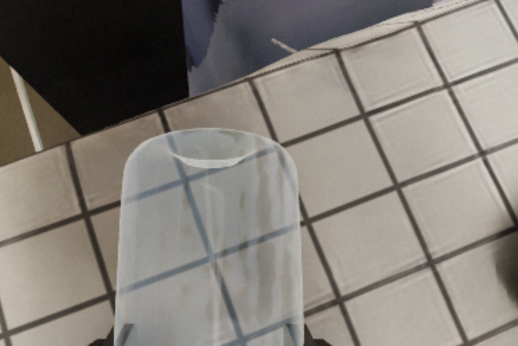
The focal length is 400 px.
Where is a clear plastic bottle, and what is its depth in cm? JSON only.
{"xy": [181, 278], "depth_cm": 10.2}
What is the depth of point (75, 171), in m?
0.187
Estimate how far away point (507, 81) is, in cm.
20.5
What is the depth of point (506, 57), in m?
0.208
